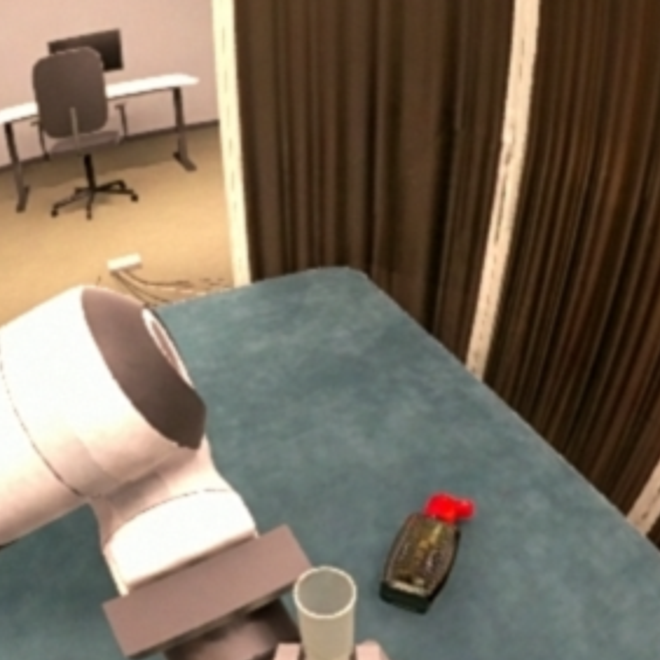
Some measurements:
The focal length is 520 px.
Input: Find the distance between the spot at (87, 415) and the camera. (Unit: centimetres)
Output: 19.5 centimetres.
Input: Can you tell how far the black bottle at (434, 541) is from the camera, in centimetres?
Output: 37.8 centimetres.
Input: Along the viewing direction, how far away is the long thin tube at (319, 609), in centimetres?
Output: 10.2 centimetres.
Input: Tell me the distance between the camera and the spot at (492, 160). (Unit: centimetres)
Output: 88.4 centimetres.
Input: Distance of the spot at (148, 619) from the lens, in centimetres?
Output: 18.3 centimetres.
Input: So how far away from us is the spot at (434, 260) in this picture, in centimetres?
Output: 95.4 centimetres.
